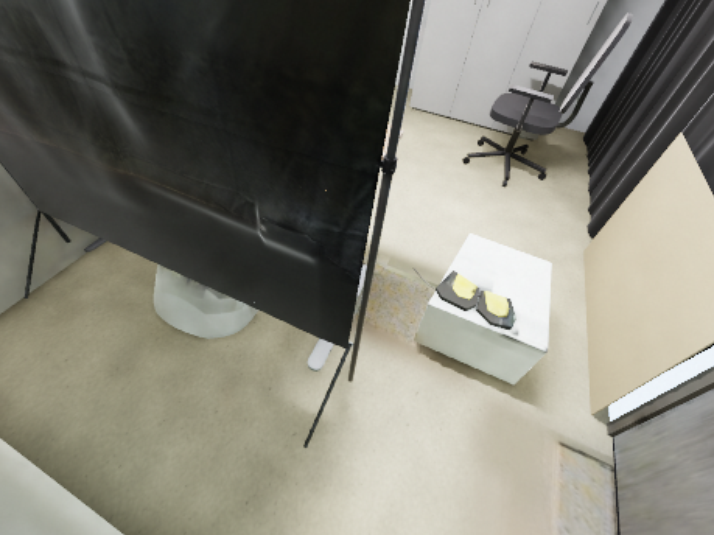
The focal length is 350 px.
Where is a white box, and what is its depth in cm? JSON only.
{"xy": [506, 296], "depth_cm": 151.7}
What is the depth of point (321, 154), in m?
0.71
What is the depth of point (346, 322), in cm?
112.0
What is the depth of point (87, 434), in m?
1.32
